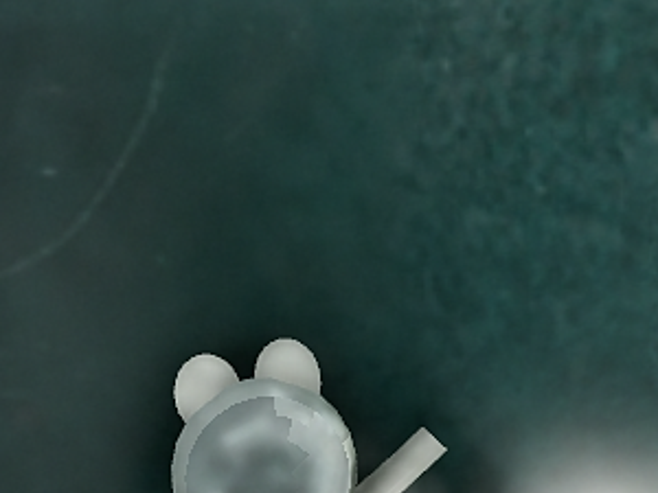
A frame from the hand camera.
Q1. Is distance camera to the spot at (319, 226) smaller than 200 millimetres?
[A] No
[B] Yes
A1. B

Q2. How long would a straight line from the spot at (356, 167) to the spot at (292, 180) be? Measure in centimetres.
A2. 0.9 centimetres

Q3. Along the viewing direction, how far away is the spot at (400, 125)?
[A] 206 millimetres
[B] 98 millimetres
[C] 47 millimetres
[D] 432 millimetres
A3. B

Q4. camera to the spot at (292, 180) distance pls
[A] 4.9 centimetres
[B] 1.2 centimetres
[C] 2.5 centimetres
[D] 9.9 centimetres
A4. D

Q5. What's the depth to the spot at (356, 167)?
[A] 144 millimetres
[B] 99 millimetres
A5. B

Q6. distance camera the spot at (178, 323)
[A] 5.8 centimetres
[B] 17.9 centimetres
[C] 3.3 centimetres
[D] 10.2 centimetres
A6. D

